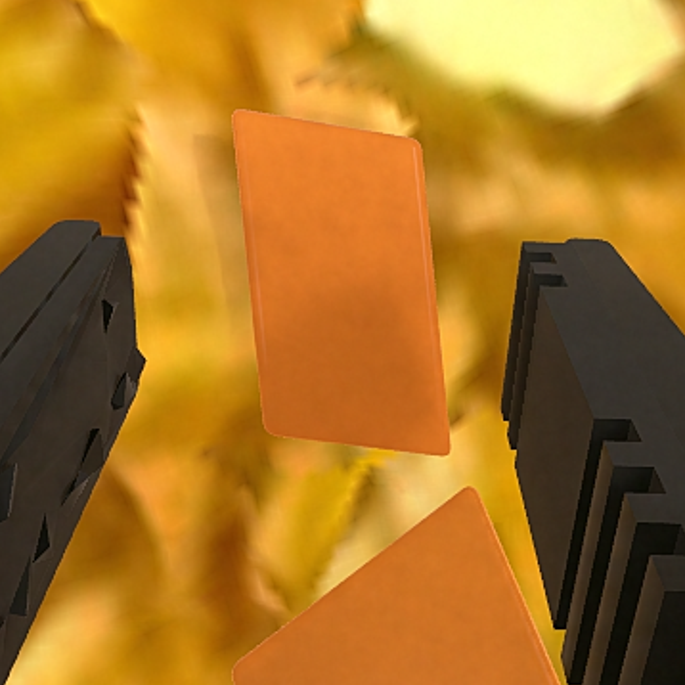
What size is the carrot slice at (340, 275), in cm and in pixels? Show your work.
Real span ~ 3.4 cm
Edge pixels: (325, 124), (357, 445)
Apparent span = sqrt((357 - 325)**2 + (445 - 124)**2) = 323 px
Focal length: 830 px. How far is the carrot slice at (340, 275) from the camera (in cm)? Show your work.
Distance = focal length * real span / apparent span = 830 * 3.4 / 323 = 8.7 cm
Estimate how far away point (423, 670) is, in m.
0.08
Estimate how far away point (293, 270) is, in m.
0.09
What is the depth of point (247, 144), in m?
0.09
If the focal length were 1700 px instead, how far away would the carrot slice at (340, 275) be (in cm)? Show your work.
Distance = focal length * real span / apparent span = 1700 * 3.4 / 323 = 17.9 cm
